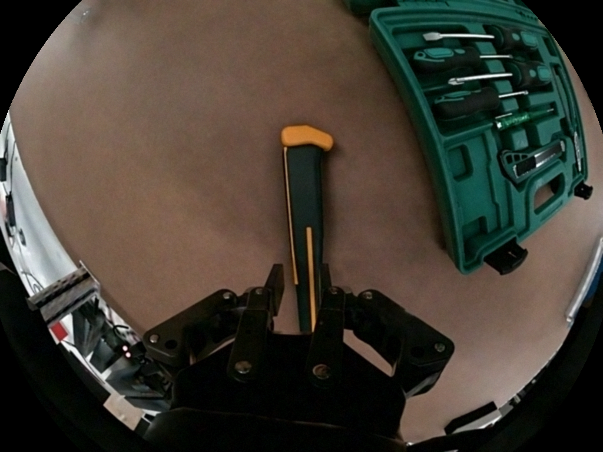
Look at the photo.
Q: Still short of the hammer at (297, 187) after the jaws advance 1 centimeter straight ahead?
A: yes
Q: How should the jaws travel relative to themselves to get to the green toolbox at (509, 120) (centimeters)? No need to be exact.
A: 20 centimeters to the right / 14 centimeters up / 1 centimeter forward
Q: Alignment to the hammer, two components please: lateral and vertical. (in centimeters) No need to be exact.
A: 0 centimeters to the left / 6 centimeters up
Q: What about the spot at (473, 283), within 10 centimeters of the jaw tips?
A: no
